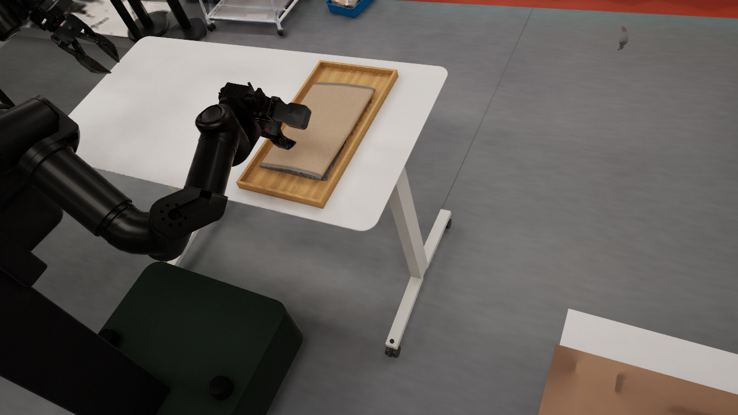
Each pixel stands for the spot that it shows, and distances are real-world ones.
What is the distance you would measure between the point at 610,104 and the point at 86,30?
6.745 feet

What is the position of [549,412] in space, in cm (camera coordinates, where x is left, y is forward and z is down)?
(-55.6, 173.6, 63.5)

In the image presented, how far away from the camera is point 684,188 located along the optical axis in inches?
83.85

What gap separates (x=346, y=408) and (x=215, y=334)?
50.1 cm

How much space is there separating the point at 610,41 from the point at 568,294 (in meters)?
1.416

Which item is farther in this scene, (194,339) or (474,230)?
(474,230)

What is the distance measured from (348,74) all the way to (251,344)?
2.884 feet

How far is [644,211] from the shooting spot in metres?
2.105

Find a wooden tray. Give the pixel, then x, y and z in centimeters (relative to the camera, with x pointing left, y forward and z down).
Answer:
[347, 160], at (5.5, 146.5, -12.2)

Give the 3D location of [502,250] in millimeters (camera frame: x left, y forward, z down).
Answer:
(-506, 2130, 163)

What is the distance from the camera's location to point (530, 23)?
9.624ft

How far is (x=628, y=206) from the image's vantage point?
2135 millimetres

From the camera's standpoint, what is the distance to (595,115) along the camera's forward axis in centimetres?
244.8

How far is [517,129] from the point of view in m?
2.492

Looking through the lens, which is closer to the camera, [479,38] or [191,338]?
[191,338]

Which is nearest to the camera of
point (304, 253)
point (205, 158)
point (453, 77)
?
point (205, 158)

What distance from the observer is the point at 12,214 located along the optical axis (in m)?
1.128

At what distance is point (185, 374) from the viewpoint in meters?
1.727
